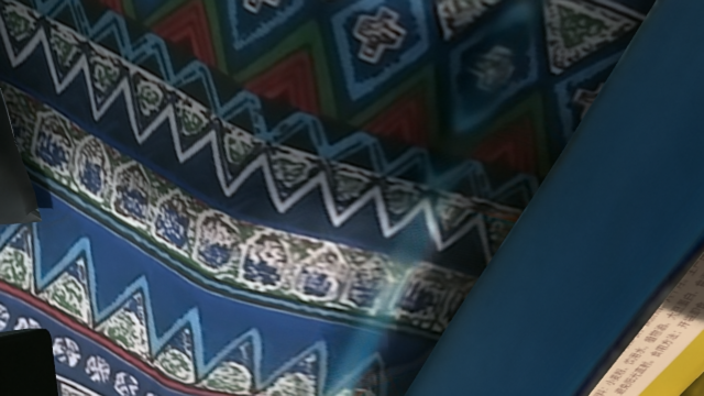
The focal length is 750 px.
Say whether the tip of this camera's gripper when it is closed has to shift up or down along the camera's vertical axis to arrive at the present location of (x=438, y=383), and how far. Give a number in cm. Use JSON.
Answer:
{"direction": "down", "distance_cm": 3.9}

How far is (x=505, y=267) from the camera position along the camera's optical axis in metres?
0.24

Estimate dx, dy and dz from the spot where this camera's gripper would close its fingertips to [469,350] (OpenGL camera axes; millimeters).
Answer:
(32, -24, -134)

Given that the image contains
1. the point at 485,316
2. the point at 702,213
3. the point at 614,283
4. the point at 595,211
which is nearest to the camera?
the point at 702,213

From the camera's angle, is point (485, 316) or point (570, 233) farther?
point (485, 316)

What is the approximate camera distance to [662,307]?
0.21m

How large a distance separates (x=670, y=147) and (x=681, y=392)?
102 mm

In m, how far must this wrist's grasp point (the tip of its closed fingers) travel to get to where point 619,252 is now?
0.07

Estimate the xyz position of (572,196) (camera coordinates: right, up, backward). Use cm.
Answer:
(6.1, 0.0, -20.8)

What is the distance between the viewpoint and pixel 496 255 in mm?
260

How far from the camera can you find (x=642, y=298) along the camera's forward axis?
13.2 cm

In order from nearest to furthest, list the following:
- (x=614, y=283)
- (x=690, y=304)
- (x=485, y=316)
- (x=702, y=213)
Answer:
(x=702, y=213)
(x=614, y=283)
(x=690, y=304)
(x=485, y=316)

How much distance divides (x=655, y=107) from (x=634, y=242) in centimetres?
4.4

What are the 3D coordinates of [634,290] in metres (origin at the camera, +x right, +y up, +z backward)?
(0.051, -0.017, -0.137)

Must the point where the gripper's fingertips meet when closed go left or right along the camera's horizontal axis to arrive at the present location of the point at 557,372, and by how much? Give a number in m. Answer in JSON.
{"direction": "right", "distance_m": 0.038}

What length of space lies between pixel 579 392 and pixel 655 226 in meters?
0.03

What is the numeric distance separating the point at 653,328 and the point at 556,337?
0.199ft

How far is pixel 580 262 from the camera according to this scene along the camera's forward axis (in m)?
0.17

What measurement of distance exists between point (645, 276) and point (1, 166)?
8.53 inches

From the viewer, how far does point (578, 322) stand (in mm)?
157

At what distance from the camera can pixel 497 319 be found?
22.0 centimetres

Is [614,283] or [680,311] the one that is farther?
[680,311]

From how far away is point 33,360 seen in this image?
93 mm

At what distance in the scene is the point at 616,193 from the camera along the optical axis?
174 mm

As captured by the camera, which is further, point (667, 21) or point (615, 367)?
point (615, 367)

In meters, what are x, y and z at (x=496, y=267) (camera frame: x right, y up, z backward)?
(0.048, -0.023, -0.252)

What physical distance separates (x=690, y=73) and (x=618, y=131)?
32 mm
